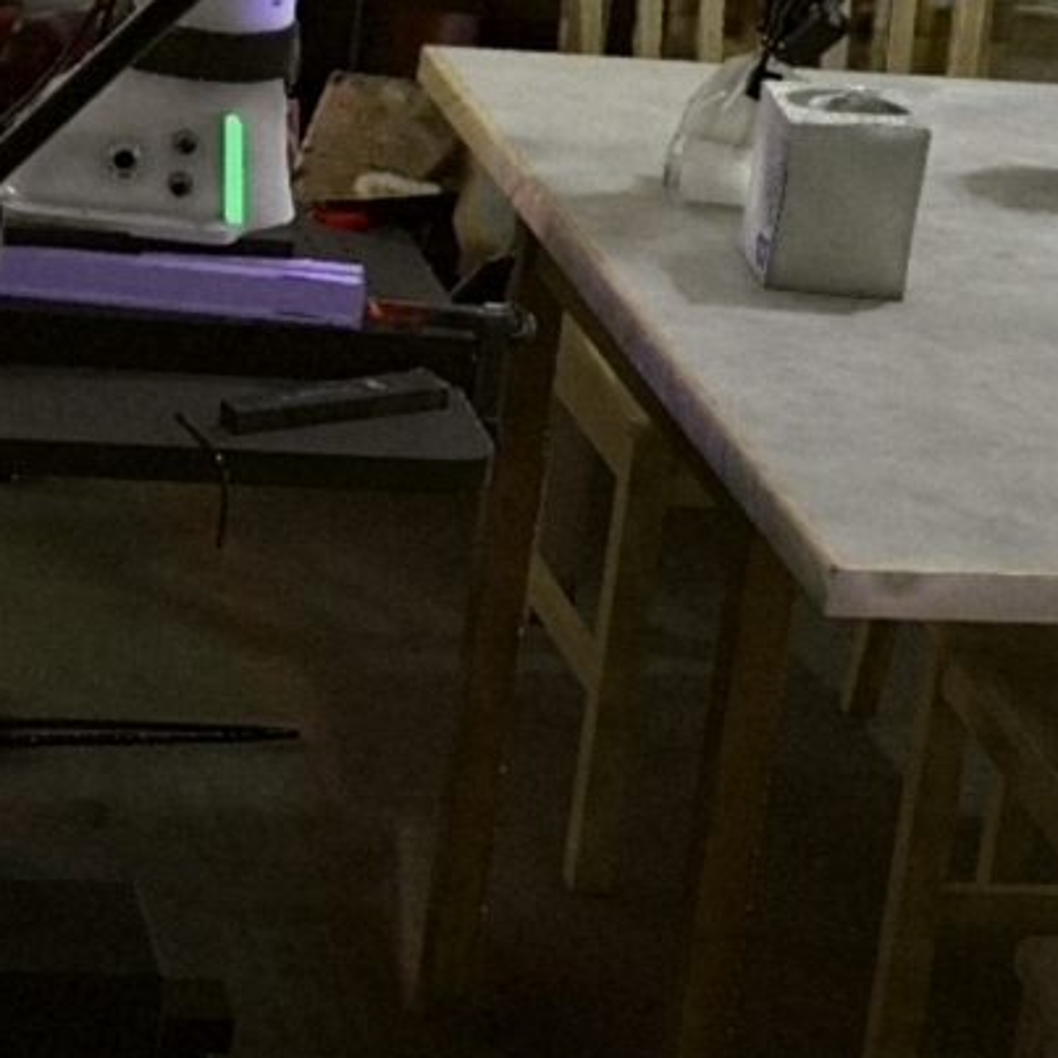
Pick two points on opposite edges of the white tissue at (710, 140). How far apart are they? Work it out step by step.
Actual size ≈ 10.7 cm
Edge pixels: (703, 201), (720, 65)
Size in the image = √((720 − 703)² + (201 − 65)²) = 137 px
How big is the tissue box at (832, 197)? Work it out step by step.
Actual size ≈ 15.6 cm
Edge pixels: (818, 294), (850, 87)
Size in the image = √((850 − 818)² + (294 − 87)²) = 209 px
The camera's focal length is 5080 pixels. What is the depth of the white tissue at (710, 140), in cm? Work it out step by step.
Distance = focal length × actual size / size in the image = 5080 × 10.7 / 137 = 396.8 cm
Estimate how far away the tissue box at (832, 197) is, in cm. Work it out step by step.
Distance = focal length × actual size / size in the image = 5080 × 15.6 / 209 = 379.2 cm
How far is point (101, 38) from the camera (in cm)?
349.7
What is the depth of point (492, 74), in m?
4.19
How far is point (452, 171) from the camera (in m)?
5.60
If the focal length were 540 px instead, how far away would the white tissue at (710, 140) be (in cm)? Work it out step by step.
Distance = focal length × actual size / size in the image = 540 × 10.7 / 137 = 42.2 cm
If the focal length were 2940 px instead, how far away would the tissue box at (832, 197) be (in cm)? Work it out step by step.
Distance = focal length × actual size / size in the image = 2940 × 15.6 / 209 = 219.4 cm
